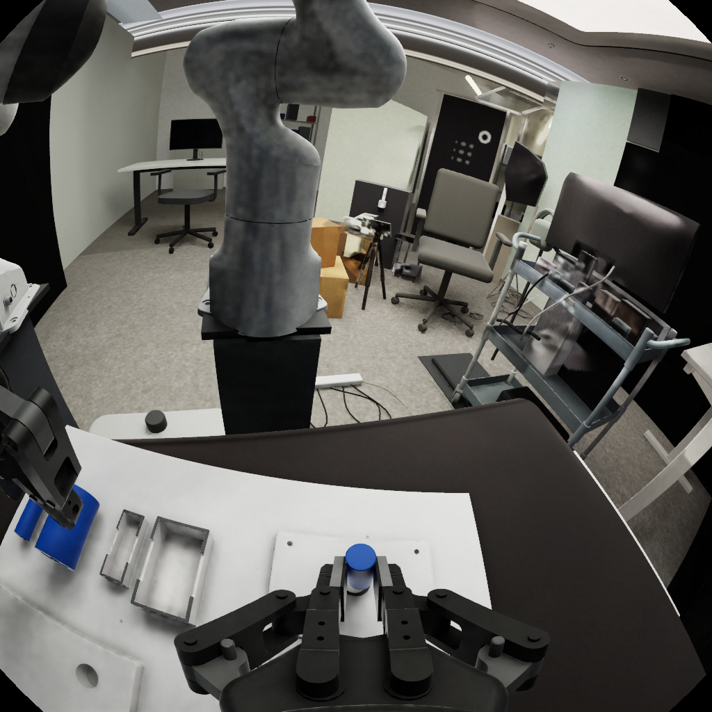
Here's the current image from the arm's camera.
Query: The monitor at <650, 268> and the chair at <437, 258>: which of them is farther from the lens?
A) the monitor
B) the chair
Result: B)
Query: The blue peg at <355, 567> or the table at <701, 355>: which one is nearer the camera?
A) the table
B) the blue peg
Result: B)
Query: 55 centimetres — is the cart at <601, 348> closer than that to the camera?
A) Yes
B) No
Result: B)
